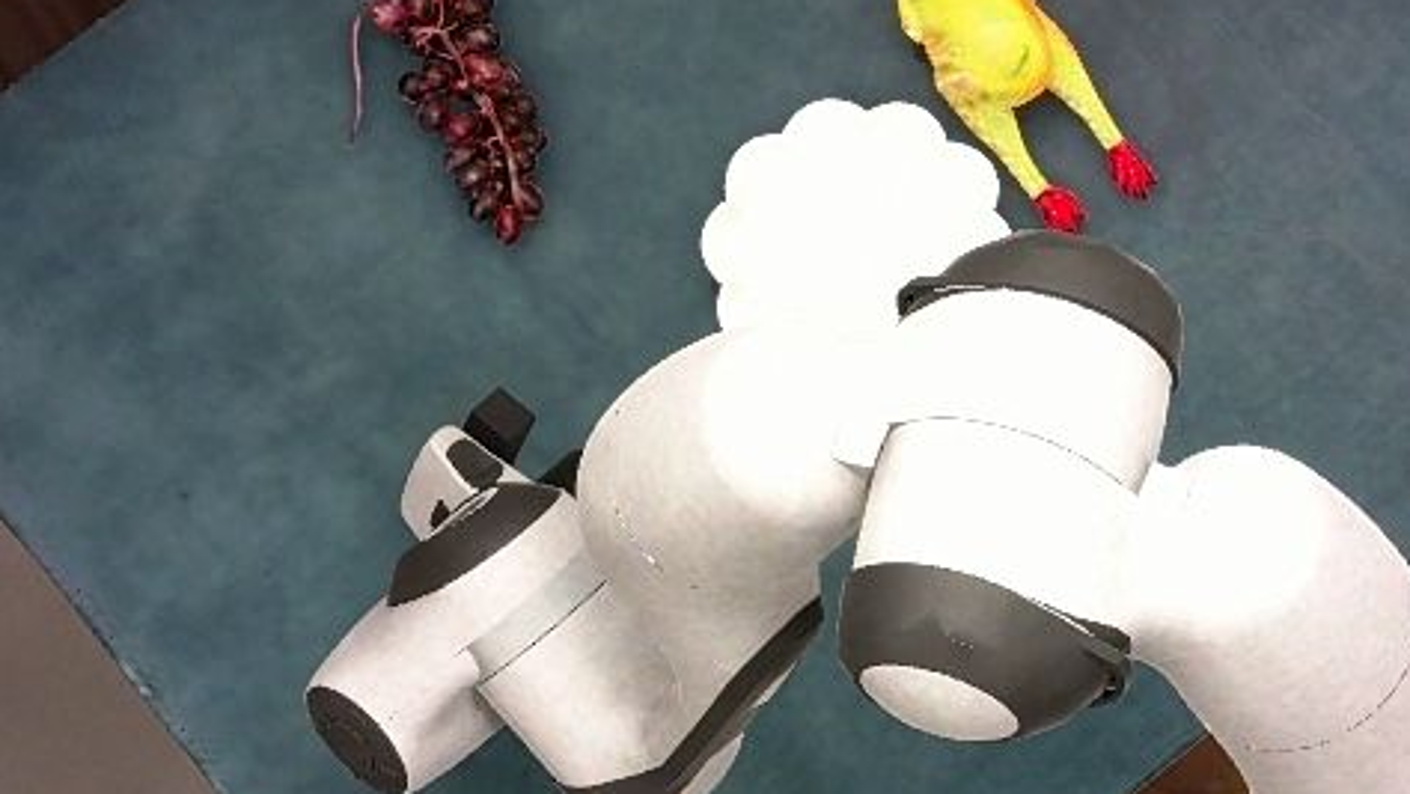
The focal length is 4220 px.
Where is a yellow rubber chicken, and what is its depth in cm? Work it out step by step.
Location: (950, 1)
Opposite edges: (937, 82), (1037, 6)
Apparent span = √((1037 - 937)² + (82 - 6)²) = 126 px
Actual span ≈ 7.0 cm
Distance from the camera = focal length × actual span / apparent span = 4220 × 7.0 / 126 = 234.4 cm
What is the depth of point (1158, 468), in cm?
172.0
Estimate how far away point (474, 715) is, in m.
2.082
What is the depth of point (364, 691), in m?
2.048
